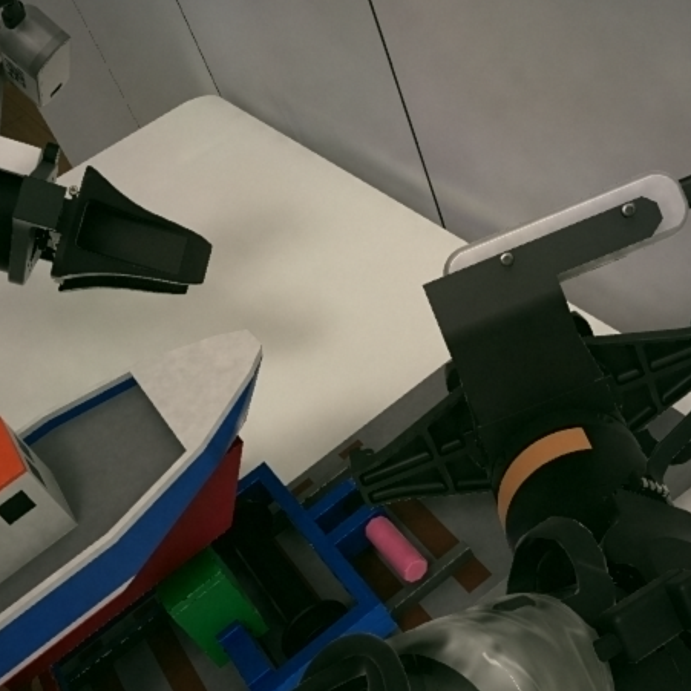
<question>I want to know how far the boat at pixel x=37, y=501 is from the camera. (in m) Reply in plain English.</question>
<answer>Relative to the camera, the boat at pixel x=37, y=501 sits at a depth of 0.391 m.</answer>
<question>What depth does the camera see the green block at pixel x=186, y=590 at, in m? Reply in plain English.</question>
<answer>The green block at pixel x=186, y=590 has a depth from the camera of 0.448 m.</answer>
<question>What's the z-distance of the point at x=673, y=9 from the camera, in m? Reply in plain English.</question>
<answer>The z-distance from the camera to the point at x=673, y=9 is 0.451 m.</answer>
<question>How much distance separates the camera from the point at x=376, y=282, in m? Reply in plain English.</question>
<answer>The distance from the camera to the point at x=376, y=282 is 0.731 m.</answer>
